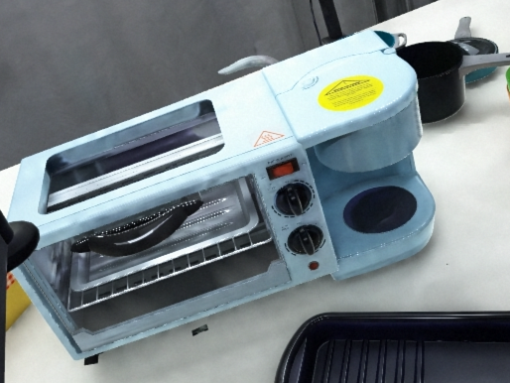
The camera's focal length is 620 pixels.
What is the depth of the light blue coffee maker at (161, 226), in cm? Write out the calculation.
Real span ≈ 43.6 cm
Opposite edges: (17, 279), (422, 131)
Span in pixels = √((422 - 17)² + (279 - 131)²) = 431 px
Distance = focal length × real span / span in pixels = 620 × 43.6 / 431 = 62.7 cm
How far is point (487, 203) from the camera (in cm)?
73.2
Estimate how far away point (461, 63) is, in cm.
86.1
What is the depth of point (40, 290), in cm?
64.5
